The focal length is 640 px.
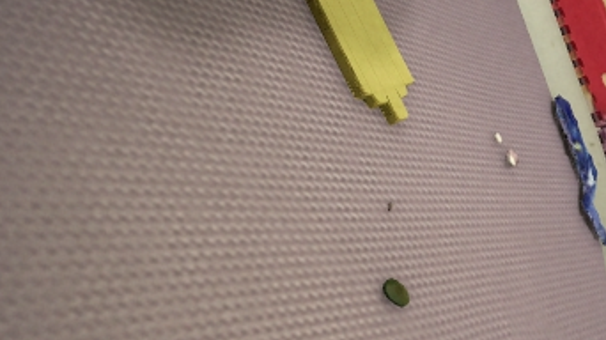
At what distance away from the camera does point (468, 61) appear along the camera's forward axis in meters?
0.71

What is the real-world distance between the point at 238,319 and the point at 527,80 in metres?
0.55

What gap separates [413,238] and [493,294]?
11.0 cm

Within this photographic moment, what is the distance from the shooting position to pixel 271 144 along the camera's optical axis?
472mm

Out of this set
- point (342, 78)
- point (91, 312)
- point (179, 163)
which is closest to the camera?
point (91, 312)

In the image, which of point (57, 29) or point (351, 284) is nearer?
point (57, 29)

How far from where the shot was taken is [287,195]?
0.46m

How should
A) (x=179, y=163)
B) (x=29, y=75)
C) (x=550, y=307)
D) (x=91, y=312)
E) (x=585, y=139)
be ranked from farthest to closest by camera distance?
(x=585, y=139)
(x=550, y=307)
(x=179, y=163)
(x=29, y=75)
(x=91, y=312)

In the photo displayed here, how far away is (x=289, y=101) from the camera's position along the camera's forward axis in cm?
50.1

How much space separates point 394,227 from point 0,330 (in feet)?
1.01

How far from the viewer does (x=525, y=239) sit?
25.76 inches

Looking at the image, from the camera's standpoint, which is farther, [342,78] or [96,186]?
[342,78]

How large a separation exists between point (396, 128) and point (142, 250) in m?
0.28

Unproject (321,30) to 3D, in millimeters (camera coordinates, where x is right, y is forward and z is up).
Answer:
(17, 558, 119)

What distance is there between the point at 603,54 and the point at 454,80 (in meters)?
0.46

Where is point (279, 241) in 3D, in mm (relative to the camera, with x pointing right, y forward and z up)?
(-16, 442, -50)

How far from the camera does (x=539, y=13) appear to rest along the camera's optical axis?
91.6 centimetres

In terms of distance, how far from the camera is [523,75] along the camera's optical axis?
79.5 cm

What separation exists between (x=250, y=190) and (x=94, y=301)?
135 millimetres

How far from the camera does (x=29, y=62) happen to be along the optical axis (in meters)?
0.37

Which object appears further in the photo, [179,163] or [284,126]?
[284,126]

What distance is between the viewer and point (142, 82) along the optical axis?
1.373 ft

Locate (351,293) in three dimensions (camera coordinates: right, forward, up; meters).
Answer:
(0.036, 0.468, -0.090)
